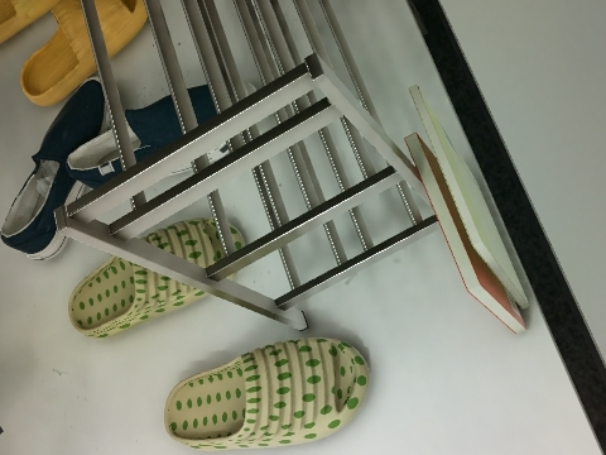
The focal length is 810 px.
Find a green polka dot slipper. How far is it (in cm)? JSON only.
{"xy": [321, 401], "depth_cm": 87.1}
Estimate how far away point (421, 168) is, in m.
0.730
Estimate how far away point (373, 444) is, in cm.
88.1
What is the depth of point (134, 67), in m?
1.181
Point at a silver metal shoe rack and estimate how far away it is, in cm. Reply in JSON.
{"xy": [71, 220], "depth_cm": 59.2}
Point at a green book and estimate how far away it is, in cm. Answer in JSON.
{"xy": [446, 152], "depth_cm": 69.8}
